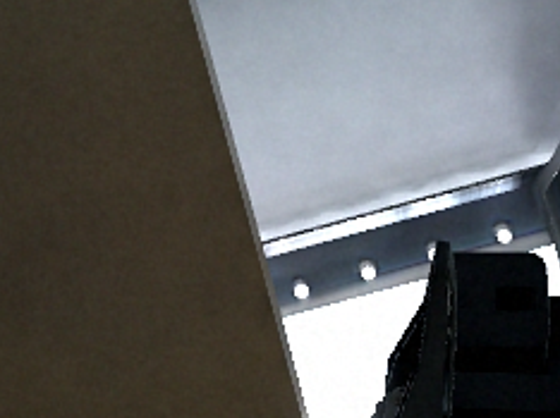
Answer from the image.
[request] Camera-to-point x=405, y=345 range, in centimeters?
[reply] Roughly 45.6 centimeters
[request] Need depth of point x=487, y=209 from the camera. (Unit: centimeters)
[reply] Roughly 98.1 centimeters
[request] Next, the distance between point x=487, y=209 and point x=350, y=151. (Unit: centimeters)
[reply] Roughly 19.1 centimeters
[request] Estimate how far point x=405, y=345 lies from point x=496, y=151 in the physical scene. (Unit: centimeters)
[reply] Roughly 48.9 centimeters
[request] What is the distance between point x=199, y=199 and point x=329, y=285, measured point to point, in centimeters?
[reply] Roughly 65.8 centimeters
[request] Depth-wise, which is further back, point x=326, y=273 or point x=199, y=199?
[reply] Point x=326, y=273
